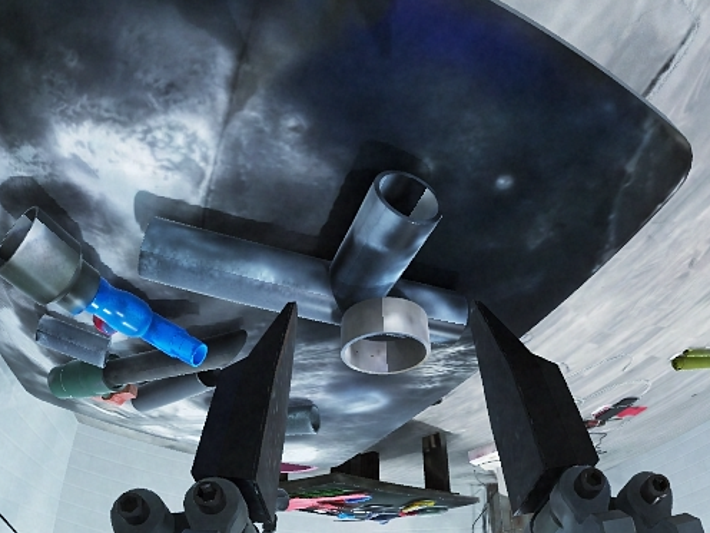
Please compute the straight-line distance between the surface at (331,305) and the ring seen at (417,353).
0.051 m
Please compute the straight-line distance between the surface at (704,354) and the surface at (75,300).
1.410 m
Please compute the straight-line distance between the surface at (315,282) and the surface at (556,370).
0.139 m
